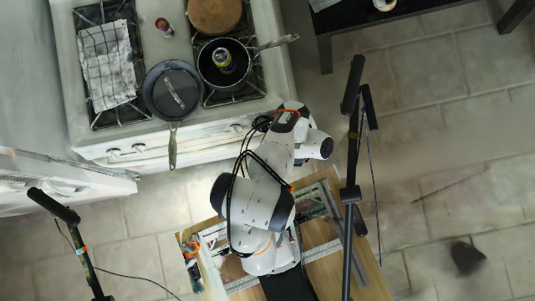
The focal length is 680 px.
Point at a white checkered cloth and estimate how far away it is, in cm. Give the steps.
Location: (117, 84)
Edge pixels: (99, 25), (118, 105)
Apparent span = sqrt((118 - 99)**2 + (105 - 25)**2) = 82 px
Actual span ~ 28.6 cm
Distance from the camera = focal length * actual span / apparent span = 680 * 28.6 / 82 = 237.2 cm
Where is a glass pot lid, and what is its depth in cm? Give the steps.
Location: (170, 99)
Edge pixels: (175, 68), (175, 117)
Apparent span = 117 - 68 = 49 px
Actual span ~ 16.7 cm
Distance from the camera = focal length * actual span / apparent span = 680 * 16.7 / 49 = 231.8 cm
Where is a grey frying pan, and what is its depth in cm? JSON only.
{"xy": [150, 79], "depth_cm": 226.7}
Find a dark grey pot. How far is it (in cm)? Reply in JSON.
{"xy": [209, 70], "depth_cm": 223.4}
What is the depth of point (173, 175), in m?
3.178
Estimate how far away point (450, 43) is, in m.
3.109
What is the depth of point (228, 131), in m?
2.354
